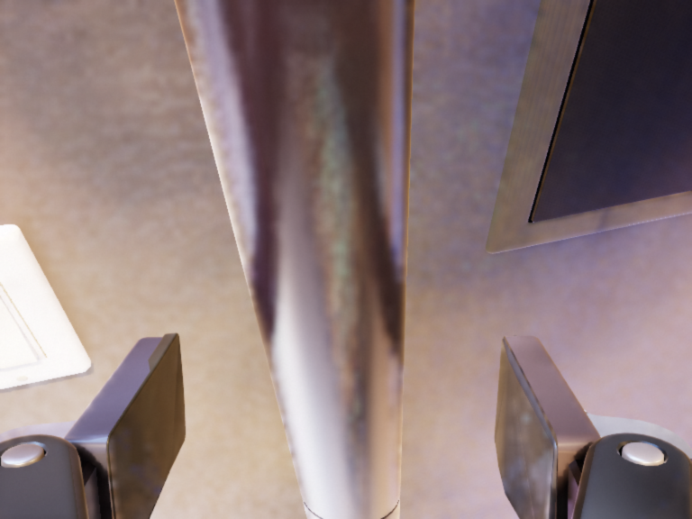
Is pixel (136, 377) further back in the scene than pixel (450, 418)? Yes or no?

No

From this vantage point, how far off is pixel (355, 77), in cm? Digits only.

6.5

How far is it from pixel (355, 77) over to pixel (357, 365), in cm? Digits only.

4.9

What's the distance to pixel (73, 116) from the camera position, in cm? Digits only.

27.2

